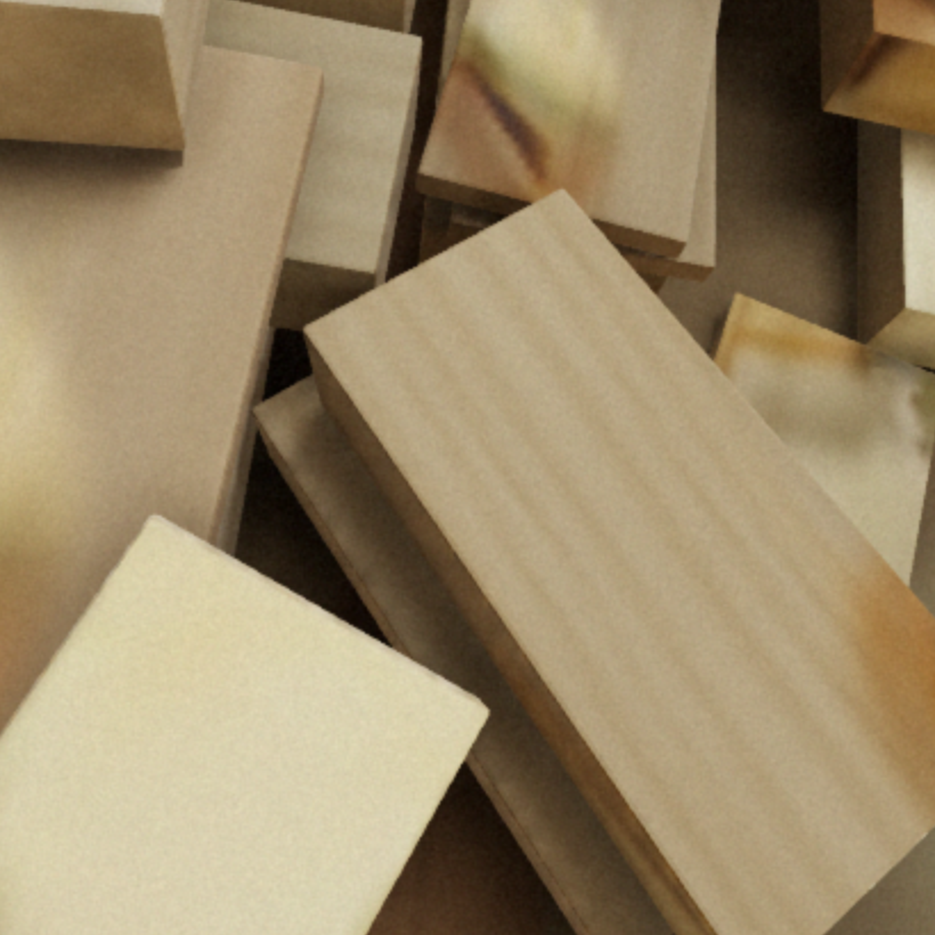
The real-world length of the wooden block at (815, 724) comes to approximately 0.10 m.
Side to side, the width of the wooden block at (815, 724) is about 0.05 m.
